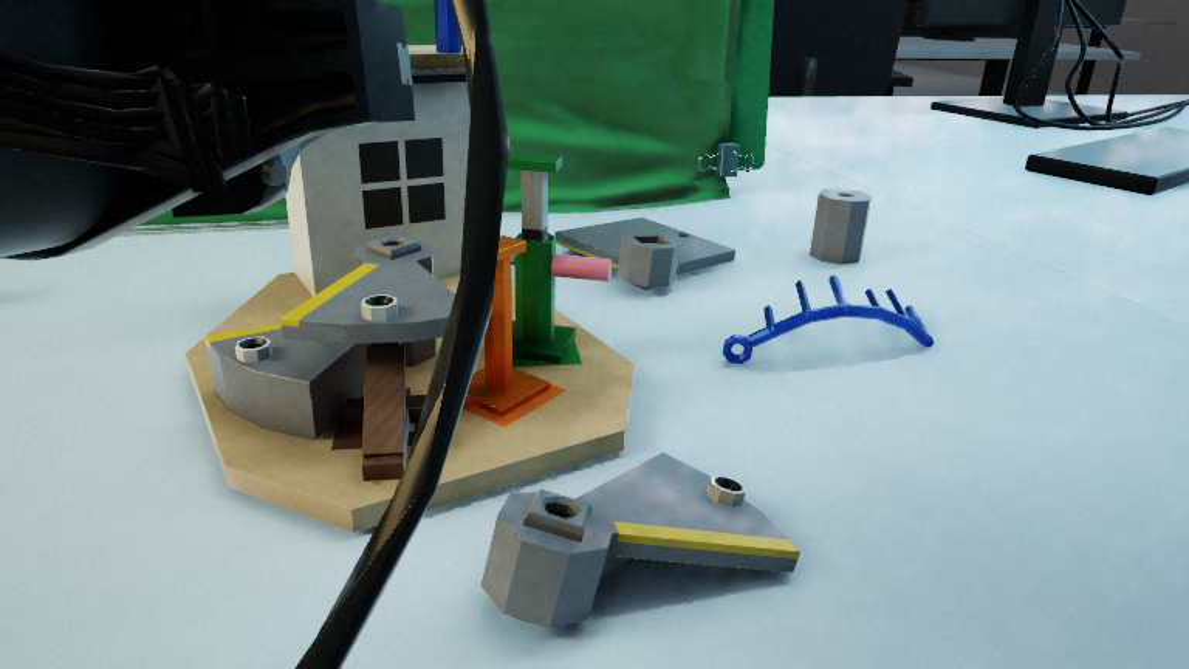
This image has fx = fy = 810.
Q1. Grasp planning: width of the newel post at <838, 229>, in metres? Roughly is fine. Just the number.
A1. 0.04

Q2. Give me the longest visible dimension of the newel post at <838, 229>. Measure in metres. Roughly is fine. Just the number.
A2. 0.06

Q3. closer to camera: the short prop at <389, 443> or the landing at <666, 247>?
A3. short prop

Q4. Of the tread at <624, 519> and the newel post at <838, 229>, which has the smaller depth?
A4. tread

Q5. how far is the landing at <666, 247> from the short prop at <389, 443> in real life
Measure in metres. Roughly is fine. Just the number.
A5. 0.28

